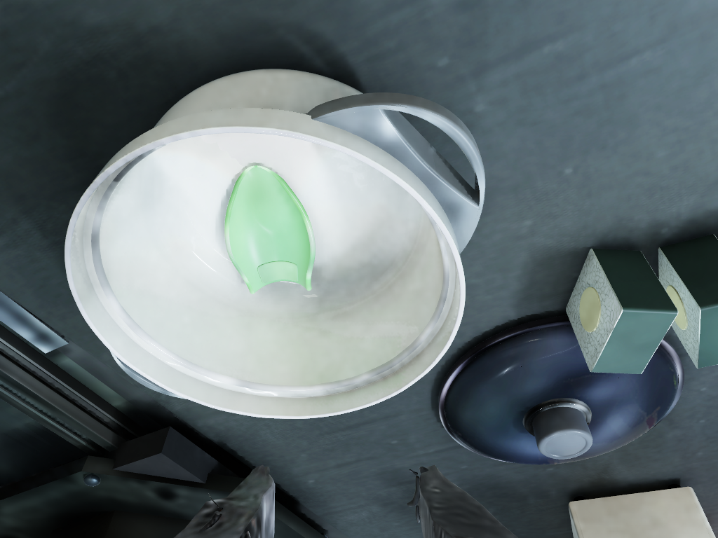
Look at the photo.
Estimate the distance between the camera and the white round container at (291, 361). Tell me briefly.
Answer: Depth: 211 millimeters.
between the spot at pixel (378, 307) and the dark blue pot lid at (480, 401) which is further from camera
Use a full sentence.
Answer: The dark blue pot lid at (480, 401) is the farther one.
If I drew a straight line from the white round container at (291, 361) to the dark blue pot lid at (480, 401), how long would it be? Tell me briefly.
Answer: Around 106 millimeters.
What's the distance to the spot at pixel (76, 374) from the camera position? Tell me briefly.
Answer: Depth: 281 millimeters.
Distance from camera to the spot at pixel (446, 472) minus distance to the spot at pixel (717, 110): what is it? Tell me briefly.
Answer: It's 156 millimeters deeper.
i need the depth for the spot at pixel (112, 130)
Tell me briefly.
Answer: Looks like 189 millimeters.
